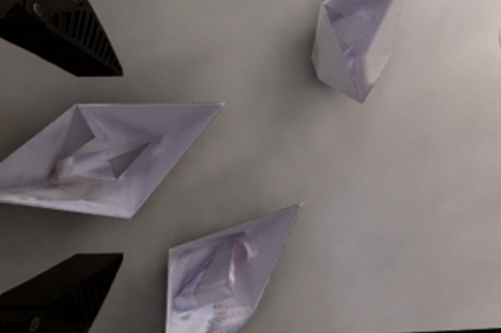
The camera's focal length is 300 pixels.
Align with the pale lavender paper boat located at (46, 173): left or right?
left
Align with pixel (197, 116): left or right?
right
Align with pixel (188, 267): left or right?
right
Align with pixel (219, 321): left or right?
right
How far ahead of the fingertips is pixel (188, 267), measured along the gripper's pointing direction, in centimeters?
approx. 8 cm
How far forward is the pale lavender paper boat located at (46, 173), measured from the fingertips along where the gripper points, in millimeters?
approx. 24 mm
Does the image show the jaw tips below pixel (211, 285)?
no
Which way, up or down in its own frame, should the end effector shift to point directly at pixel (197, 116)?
up
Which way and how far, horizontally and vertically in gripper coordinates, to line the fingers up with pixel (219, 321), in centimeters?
right: 6 cm, down: 13 cm
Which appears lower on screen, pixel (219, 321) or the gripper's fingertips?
pixel (219, 321)
